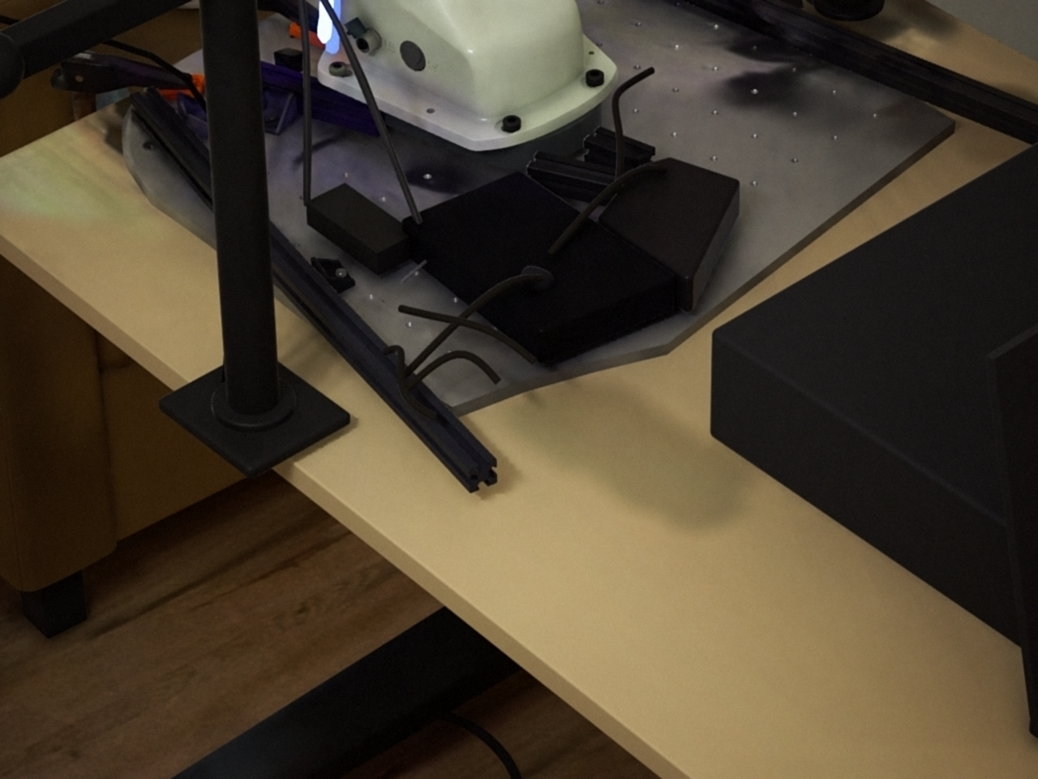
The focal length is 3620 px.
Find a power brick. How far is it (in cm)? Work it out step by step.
Pixel: (694, 226)
Endpoints: (613, 197), (721, 250)
Size in pixels = √((721 - 613)² + (250 - 197)²) = 120 px
True size ≈ 8.2 cm
Depth = focal length · true size / size in pixels = 3620 · 8.2 / 120 = 247.4 cm
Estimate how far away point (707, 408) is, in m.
2.342
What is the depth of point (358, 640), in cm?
326.0
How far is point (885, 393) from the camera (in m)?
2.209
